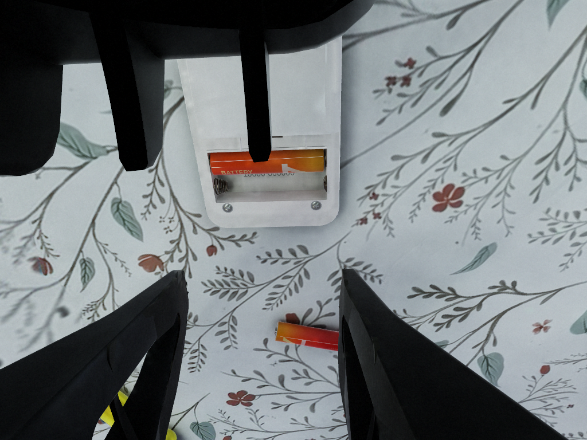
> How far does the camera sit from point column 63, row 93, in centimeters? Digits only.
14.7
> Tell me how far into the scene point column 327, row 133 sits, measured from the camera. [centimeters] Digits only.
13.5
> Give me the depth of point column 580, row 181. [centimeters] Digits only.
16.0
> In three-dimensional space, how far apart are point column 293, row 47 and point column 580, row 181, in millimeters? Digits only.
187
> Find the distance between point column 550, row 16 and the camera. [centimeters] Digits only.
12.9
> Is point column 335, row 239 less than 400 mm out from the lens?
yes
